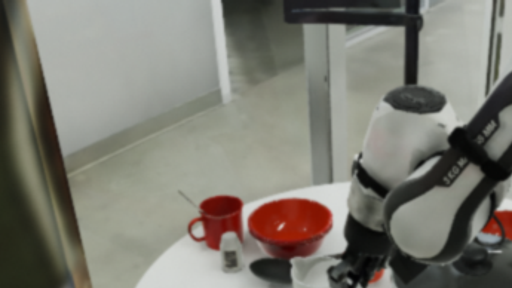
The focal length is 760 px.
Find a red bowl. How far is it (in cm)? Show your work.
Location: (297, 223)
Endpoints: (247, 219), (332, 219)
Apparent size = 332 − 247 = 85 px
Physical size ≈ 16.2 cm
Distance from the camera = focal length × physical size ÷ apparent size = 760 × 16.2 ÷ 85 = 144.8 cm
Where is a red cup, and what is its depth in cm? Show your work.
Location: (221, 223)
Endpoints: (188, 223), (243, 223)
Apparent size = 243 − 188 = 55 px
Physical size ≈ 10.6 cm
Distance from the camera = focal length × physical size ÷ apparent size = 760 × 10.6 ÷ 55 = 146.5 cm
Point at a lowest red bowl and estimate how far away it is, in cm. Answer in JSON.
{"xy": [278, 250], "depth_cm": 140.2}
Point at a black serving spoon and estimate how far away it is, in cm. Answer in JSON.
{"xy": [272, 269], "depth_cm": 139.1}
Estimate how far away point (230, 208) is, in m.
1.522
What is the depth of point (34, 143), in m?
0.801
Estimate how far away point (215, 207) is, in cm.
152.0
